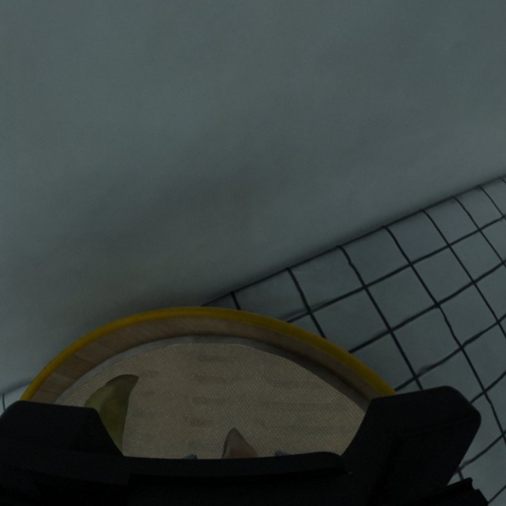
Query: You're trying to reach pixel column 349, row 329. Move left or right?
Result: I'd say right.
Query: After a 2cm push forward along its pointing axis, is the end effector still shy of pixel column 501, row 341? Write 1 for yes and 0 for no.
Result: 1
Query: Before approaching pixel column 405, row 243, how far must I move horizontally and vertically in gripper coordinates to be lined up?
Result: You'd move 14.5cm to the right and 8.8cm up.
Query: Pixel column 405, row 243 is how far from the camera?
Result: Estimated at 23.6cm.
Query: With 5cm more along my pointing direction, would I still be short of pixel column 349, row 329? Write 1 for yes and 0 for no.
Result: 1
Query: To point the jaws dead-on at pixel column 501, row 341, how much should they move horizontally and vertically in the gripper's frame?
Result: Shift 21.4cm to the right and 2.7cm up.
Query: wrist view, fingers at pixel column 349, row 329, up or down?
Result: Up, toward pixel column 349, row 329.
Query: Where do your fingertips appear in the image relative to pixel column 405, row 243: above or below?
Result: In the image, the fingertips are below pixel column 405, row 243.
